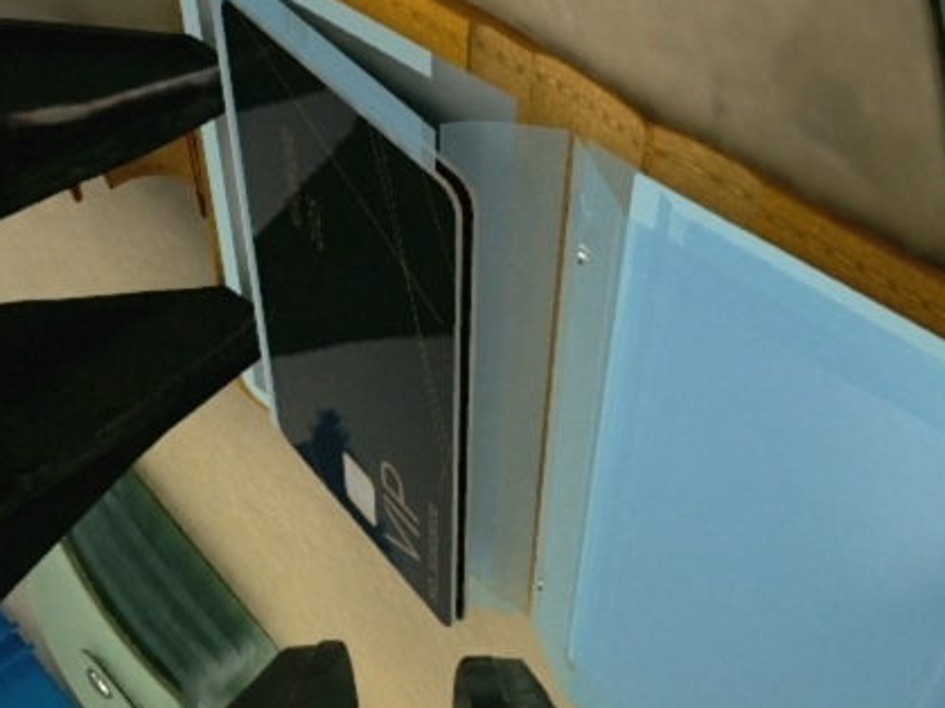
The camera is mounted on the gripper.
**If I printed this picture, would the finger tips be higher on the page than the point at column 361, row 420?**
no

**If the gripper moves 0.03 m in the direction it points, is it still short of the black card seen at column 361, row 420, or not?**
yes

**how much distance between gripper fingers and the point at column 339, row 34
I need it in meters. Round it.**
0.08 m

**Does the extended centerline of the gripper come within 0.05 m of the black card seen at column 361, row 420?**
yes

